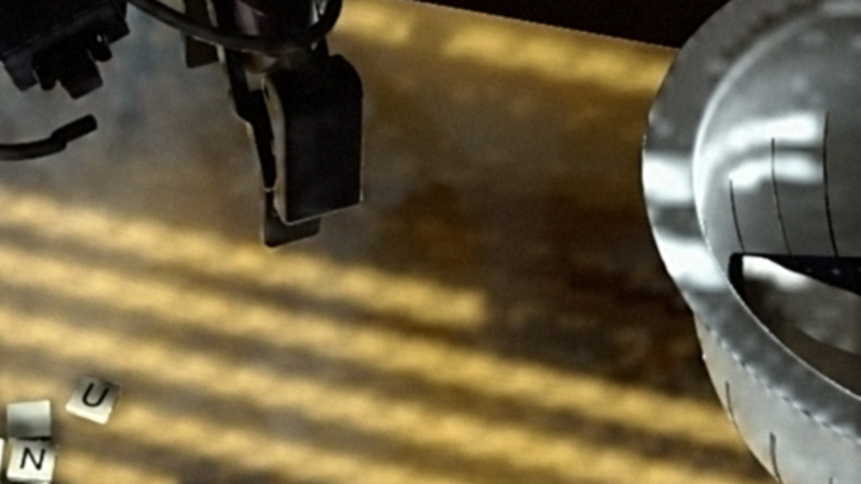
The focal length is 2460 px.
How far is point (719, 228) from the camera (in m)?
1.01
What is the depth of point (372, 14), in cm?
118.9
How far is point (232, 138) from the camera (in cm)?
113.9
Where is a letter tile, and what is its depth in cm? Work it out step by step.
Position in the image: (34, 454)
Endpoints: (10, 459), (55, 464)
Span in pixels = √((55 − 10)² + (464 − 459)²) = 45 px
Actual span ≈ 1.9 cm
Distance = focal length × actual span / span in pixels = 2460 × 1.9 / 45 = 103.9 cm
